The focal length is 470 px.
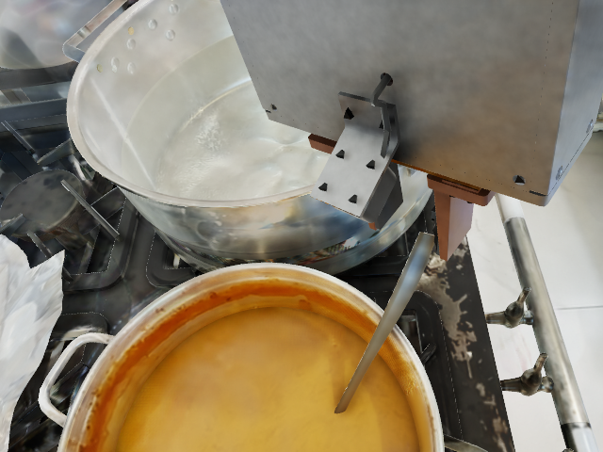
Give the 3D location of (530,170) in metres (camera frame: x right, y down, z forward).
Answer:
(0.078, -0.019, 0.161)

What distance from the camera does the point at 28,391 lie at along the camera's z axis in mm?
621

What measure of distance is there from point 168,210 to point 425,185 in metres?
0.252

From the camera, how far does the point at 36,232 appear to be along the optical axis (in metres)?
0.645

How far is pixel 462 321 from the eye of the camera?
1.546 feet

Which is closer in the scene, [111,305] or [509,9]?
[509,9]

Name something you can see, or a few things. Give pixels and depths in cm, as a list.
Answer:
- black gas stove (445,280): 50.0 cm
- stove grate (77,284): 56.5 cm
- metal ladle (420,248): 30.6 cm

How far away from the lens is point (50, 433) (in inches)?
21.18

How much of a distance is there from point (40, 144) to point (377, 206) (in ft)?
2.506

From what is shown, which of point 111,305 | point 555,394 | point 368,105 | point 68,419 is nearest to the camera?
point 368,105

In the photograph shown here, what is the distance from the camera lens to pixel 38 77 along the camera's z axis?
847 mm

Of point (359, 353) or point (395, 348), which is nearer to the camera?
point (395, 348)

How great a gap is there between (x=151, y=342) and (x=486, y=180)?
0.313 meters

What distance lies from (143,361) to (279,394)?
0.117m

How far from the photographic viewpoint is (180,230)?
43.0 centimetres

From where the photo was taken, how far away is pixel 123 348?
1.225ft

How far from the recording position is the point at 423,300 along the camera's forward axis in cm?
48.4

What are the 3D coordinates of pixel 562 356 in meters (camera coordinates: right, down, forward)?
(0.254, 0.127, 0.462)
